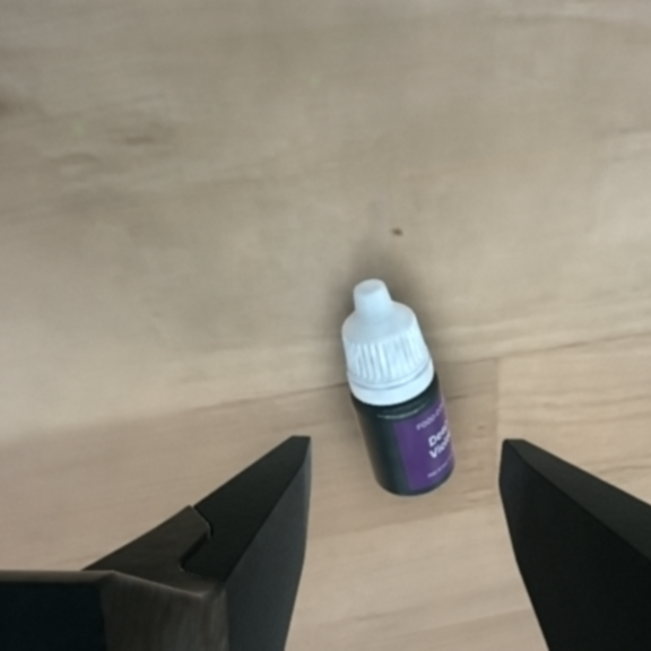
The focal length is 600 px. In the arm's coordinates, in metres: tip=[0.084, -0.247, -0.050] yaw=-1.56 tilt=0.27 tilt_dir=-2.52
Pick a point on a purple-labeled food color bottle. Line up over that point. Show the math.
Purple-labeled food color bottle: pixel (402, 433)
Spot straight below the gripper: (394, 432)
Gap right in the image ≈ 0.002 m
Gap up in the image ≈ 0.000 m
Image right, in the arm's axes = (cos(yaw), sin(yaw)) = (cos(-1.56), sin(-1.56)) = (0.011, -1.000)
Image up, in the arm's axes = (-sin(yaw), cos(yaw)) = (1.000, 0.011)
Move = gap right × image right + gap up × image up = 0.002 × (0.011, -1.000) + 0.000 × (1.000, 0.011) = (0.000, -0.002) m
Goal = tip + move = (0.084, -0.247) + (0.000, -0.002) = (0.084, -0.249) m
Distance to move = √(0.000² + (-0.002)²) = 0.002 m
Already lined up (within 0.02 m)? 0.002 < 0.02, so yes
